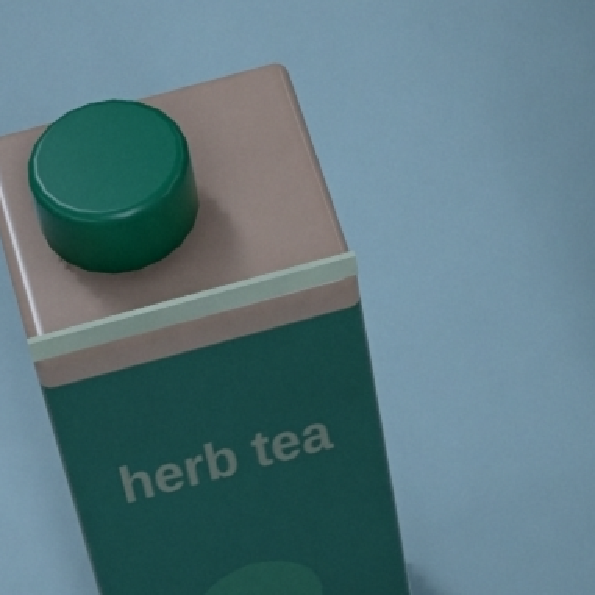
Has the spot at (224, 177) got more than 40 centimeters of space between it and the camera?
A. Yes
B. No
A

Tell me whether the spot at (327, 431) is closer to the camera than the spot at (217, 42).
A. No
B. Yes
B

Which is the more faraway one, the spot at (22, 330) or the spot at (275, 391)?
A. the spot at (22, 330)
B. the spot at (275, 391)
A

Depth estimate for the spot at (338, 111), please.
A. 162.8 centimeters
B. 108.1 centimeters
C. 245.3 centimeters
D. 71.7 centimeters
D

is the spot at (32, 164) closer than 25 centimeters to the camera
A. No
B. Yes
A

